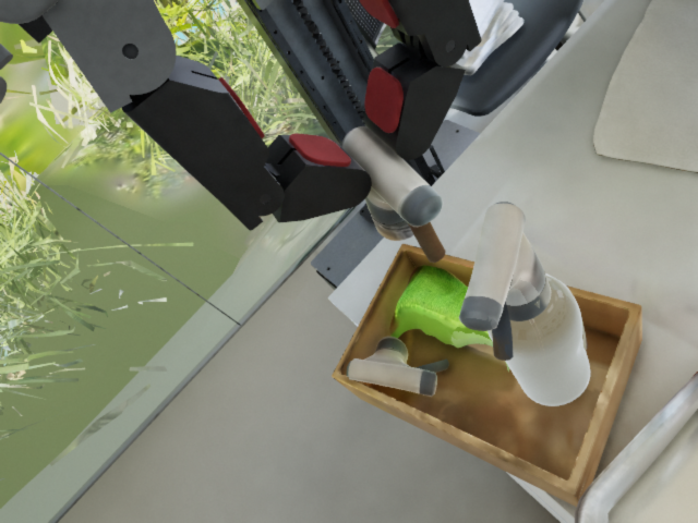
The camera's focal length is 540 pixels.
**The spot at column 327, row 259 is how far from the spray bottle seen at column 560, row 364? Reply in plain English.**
Close to 0.960 metres.

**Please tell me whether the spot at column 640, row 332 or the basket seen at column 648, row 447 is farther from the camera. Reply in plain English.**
The spot at column 640, row 332 sits farther back.

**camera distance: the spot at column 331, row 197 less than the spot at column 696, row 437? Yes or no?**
Yes.

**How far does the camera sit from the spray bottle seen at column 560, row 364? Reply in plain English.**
Roughly 0.387 metres from the viewpoint.

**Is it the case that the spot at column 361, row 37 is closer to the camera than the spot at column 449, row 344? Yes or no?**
No.

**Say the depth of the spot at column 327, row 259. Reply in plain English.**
The depth is 1.322 metres.

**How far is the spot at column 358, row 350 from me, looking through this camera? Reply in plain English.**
That's 0.528 metres.

